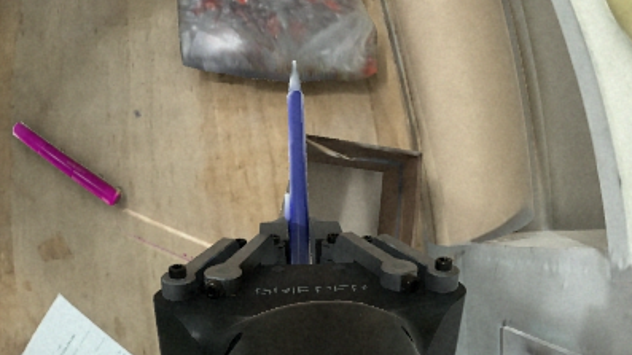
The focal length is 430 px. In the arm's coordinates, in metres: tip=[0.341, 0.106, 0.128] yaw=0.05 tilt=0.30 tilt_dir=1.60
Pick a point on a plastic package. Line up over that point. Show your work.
Plastic package: pixel (300, 2)
Where the gripper would land: (287, 219)
Offset right in the picture ≈ 0.012 m
Offset up in the picture ≈ 0.184 m
Picture right, in the arm's axes = (cos(yaw), sin(yaw)) = (cos(0.05), sin(0.05)) = (0.999, 0.050)
Picture up, in the arm's axes = (-sin(yaw), cos(yaw)) = (-0.050, 0.999)
Move = offset right * picture right + offset up * picture up = 0.012 * (0.999, 0.050) + 0.184 * (-0.050, 0.999) = (0.003, 0.184) m
Goal = tip + move = (0.341, 0.106) + (0.003, 0.184) = (0.344, 0.290) m
Distance to move = sqrt(0.003^2 + 0.184^2) = 0.184 m
Lined up already (within 0.02 m)? 0.184 >= 0.02, so no
